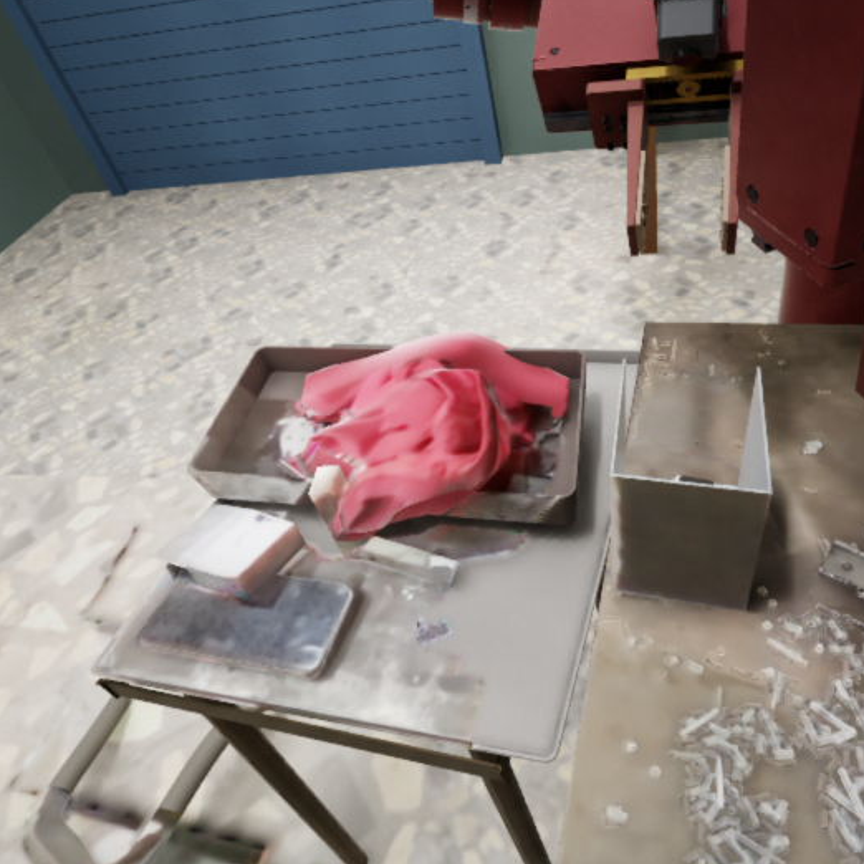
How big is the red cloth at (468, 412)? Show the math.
True size ≈ 24.9 cm
Endpoints: (304, 465), (569, 381)
Size in pixels = √((569 − 304)² + (465 − 381)²) = 278 px
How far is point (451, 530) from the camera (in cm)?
59.9
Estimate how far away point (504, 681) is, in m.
0.49
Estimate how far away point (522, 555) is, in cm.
57.0
